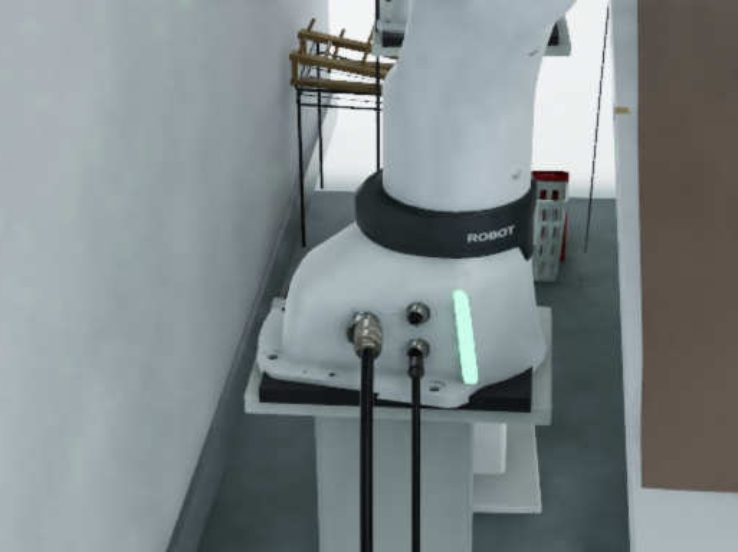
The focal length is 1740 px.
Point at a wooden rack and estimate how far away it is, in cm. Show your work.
Location: (343, 85)
Endpoints: (292, 51), (366, 58)
Size in pixels = √((366 - 292)² + (58 - 51)²) = 74 px
Actual size ≈ 12.3 cm
Distance from the camera = focal length · actual size / size in pixels = 1740 · 12.3 / 74 = 289.2 cm
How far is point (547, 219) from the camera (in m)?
2.846
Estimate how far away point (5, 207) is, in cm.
142.1
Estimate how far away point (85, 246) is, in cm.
167.4
